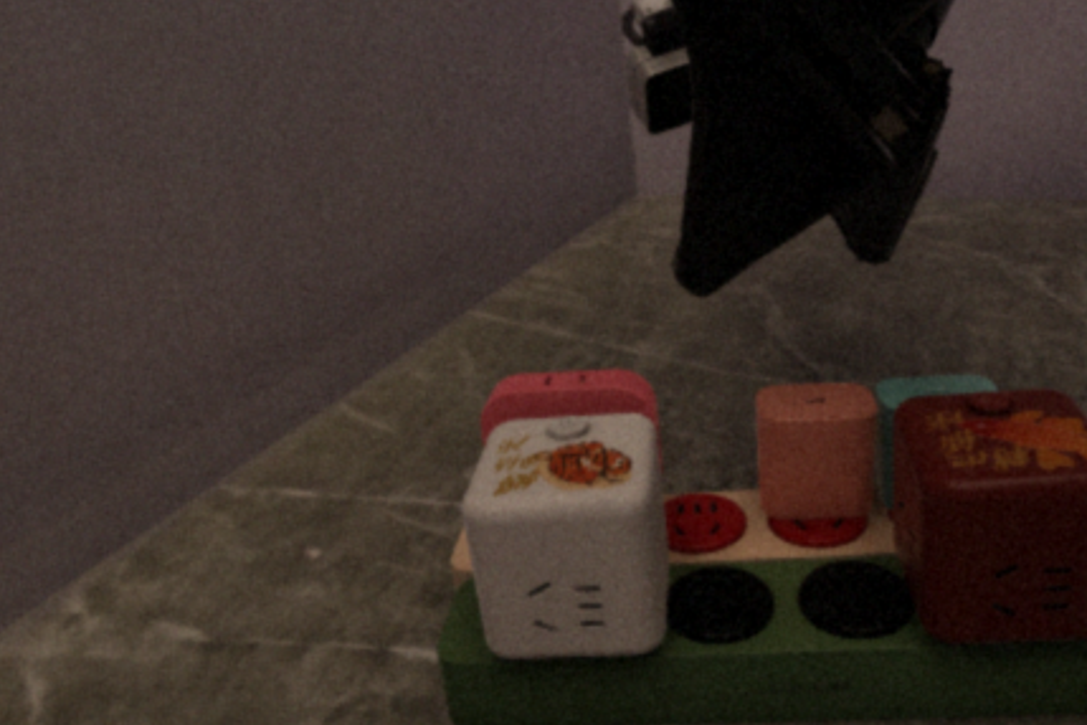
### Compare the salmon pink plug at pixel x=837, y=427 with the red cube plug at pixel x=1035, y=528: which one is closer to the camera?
red cube plug

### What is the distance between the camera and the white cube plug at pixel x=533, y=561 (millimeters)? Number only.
277

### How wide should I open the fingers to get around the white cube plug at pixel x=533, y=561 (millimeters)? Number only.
62

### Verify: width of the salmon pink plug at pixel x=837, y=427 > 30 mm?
yep

